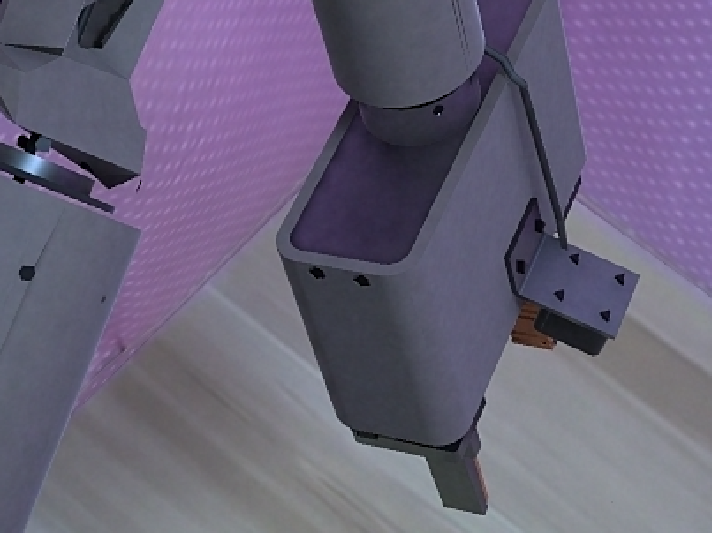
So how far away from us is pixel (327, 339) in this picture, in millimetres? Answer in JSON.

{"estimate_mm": 608}

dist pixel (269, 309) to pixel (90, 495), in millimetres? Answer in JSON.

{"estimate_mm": 145}

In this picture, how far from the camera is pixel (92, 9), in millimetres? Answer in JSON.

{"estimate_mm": 548}

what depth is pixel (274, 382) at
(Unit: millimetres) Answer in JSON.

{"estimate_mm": 1097}

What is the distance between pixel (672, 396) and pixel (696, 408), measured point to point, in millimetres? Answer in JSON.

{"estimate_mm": 15}

